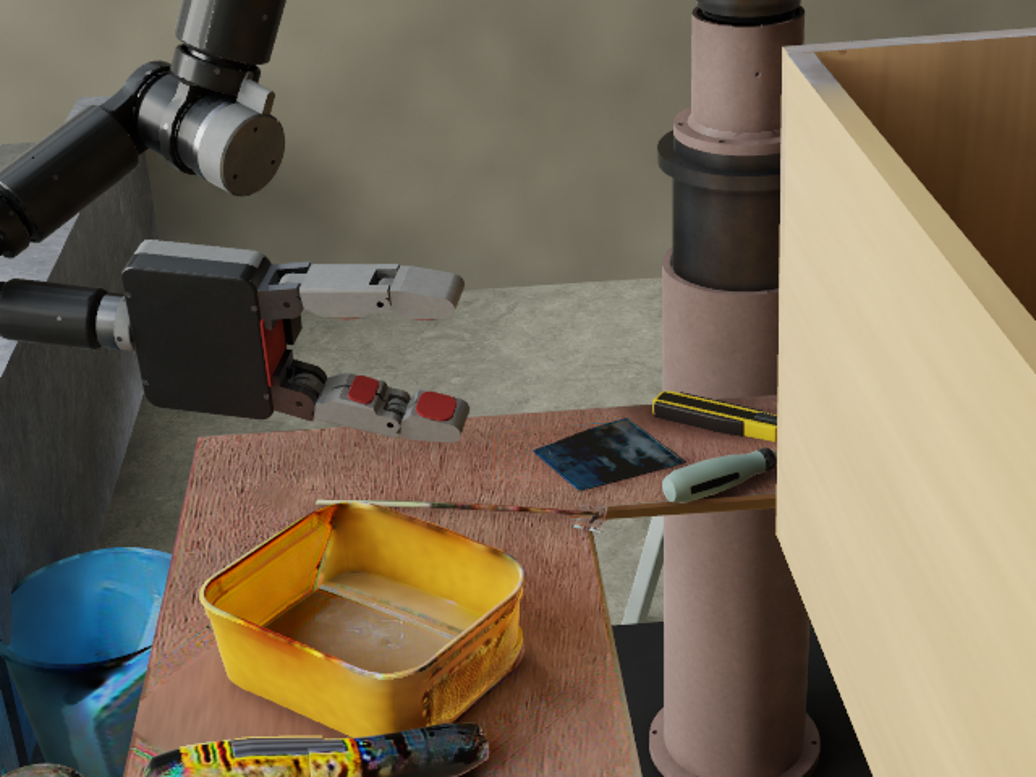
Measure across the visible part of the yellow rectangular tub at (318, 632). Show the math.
Real span ~ 21.2 cm
Edges: (228, 565), (506, 675)
Span in the image = sqrt((506 - 228)**2 + (675 - 565)**2) = 299 px
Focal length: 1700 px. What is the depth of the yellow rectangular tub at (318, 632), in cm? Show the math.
Distance from the camera = focal length * real span / span in the image = 1700 * 21.2 / 299 = 120.5 cm
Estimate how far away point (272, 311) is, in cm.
134.0
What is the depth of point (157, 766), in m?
1.046
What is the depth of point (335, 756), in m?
1.062
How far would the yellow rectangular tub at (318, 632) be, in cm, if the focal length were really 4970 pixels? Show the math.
Distance from the camera = focal length * real span / span in the image = 4970 * 21.2 / 299 = 352.4 cm
